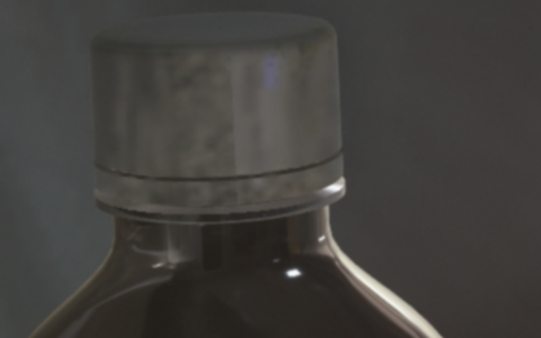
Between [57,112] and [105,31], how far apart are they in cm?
10.4

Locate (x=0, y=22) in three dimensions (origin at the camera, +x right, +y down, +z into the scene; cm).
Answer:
(-5.0, -2.7, 36.3)

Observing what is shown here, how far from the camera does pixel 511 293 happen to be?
0.947 feet

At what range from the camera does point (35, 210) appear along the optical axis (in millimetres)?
365

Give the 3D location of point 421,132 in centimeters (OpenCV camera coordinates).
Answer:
(2.3, -0.6, 29.5)

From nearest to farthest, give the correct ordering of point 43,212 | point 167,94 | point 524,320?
point 167,94 < point 524,320 < point 43,212

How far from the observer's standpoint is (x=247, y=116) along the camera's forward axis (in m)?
0.240

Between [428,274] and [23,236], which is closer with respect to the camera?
[428,274]

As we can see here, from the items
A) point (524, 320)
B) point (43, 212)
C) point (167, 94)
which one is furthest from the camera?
point (43, 212)

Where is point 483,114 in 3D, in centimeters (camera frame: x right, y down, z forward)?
(3.1, -0.8, 28.6)

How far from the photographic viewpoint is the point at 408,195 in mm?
299

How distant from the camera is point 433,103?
0.961 ft

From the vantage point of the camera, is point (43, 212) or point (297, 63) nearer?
point (297, 63)

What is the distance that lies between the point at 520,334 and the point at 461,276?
0.013 metres

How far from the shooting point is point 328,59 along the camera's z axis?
0.248 metres

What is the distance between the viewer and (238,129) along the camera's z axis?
9.44 inches

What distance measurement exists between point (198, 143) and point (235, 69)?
0.034 ft

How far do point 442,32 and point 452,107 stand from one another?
0.037ft

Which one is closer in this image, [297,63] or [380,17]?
[297,63]

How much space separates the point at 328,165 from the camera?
0.817 feet

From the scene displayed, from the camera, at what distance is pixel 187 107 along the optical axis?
23.9cm

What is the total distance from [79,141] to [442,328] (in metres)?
0.086

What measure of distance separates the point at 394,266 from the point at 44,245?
8.7 cm
